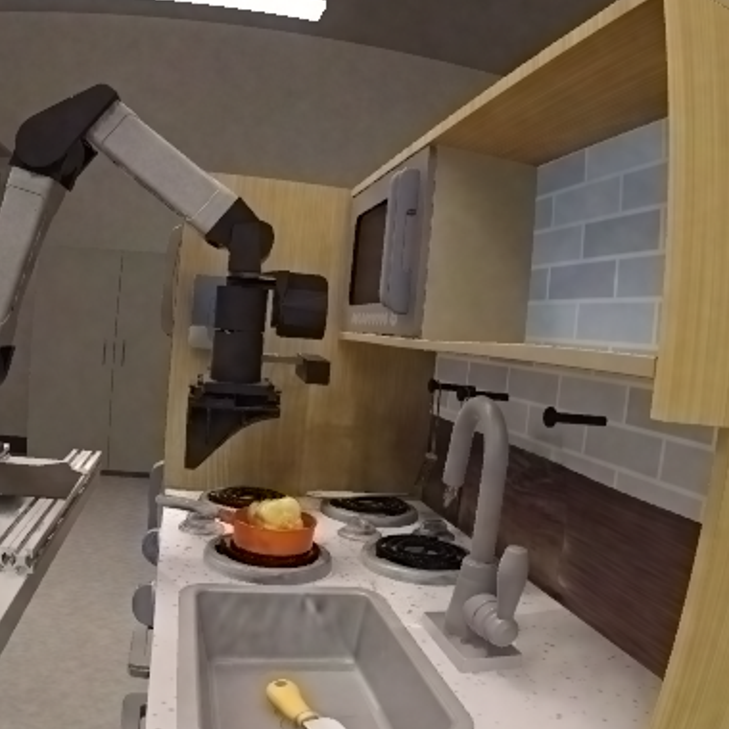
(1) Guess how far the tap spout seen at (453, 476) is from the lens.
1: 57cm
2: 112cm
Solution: 1
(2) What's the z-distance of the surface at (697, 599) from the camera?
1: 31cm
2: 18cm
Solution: 1
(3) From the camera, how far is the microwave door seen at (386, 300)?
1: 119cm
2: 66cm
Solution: 2
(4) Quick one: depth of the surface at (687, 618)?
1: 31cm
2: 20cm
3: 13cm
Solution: 1
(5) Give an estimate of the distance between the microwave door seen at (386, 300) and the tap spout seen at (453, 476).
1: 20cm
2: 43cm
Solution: 1
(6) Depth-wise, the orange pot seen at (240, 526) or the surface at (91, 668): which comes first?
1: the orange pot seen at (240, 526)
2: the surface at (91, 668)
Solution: 1
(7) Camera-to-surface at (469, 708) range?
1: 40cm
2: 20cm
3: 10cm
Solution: 1
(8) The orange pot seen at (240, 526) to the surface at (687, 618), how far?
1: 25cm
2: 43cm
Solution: 2
